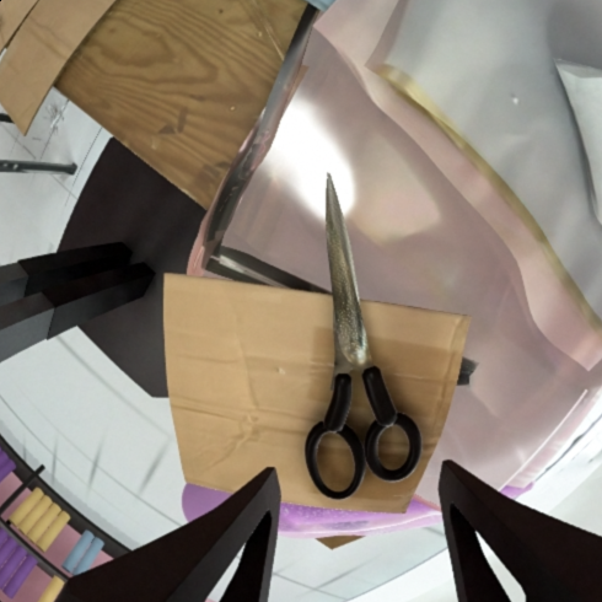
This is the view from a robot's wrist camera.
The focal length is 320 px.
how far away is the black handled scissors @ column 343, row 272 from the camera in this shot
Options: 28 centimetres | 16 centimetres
16 centimetres
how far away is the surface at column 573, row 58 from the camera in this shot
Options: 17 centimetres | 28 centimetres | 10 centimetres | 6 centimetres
10 centimetres
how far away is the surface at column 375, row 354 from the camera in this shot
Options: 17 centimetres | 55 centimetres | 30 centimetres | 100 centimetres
17 centimetres
